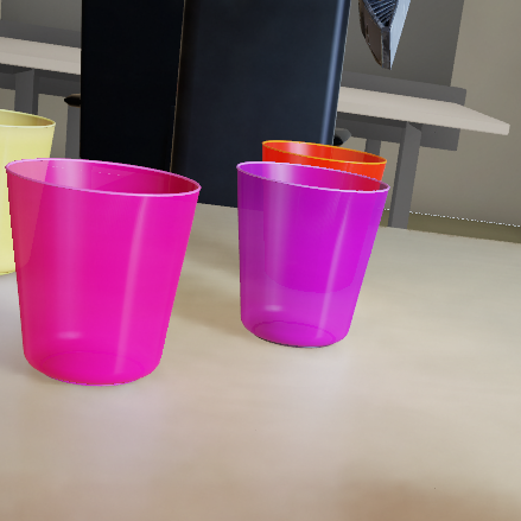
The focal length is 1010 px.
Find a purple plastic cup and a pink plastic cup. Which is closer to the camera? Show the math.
Purple plastic cup: pixel (281, 251), depth ~ 48.7 cm
Pink plastic cup: pixel (138, 230), depth ~ 39.3 cm
Compare the depths: 39.3 < 48.7
Closer: pink plastic cup
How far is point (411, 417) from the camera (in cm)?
44.2
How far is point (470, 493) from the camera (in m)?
0.374
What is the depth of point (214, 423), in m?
0.402
